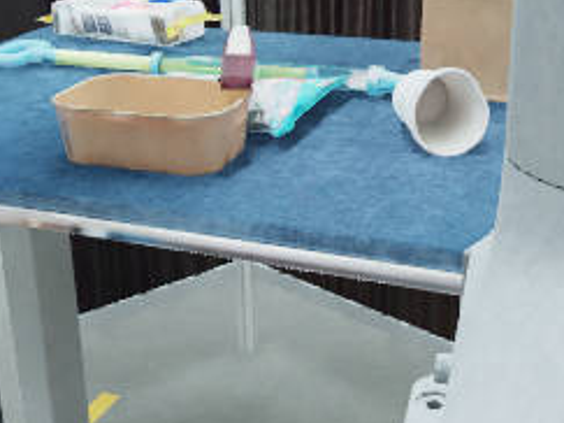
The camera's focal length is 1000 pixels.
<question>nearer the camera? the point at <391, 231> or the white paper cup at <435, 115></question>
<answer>The point at <391, 231></answer>
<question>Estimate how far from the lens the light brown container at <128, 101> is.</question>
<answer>94.9cm</answer>
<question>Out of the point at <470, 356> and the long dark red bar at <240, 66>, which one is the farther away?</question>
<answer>The long dark red bar at <240, 66></answer>
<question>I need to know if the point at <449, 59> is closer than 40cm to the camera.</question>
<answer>No</answer>
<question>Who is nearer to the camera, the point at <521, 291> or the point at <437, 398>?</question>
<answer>The point at <521, 291></answer>
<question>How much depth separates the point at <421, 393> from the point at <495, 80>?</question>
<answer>52.1cm</answer>
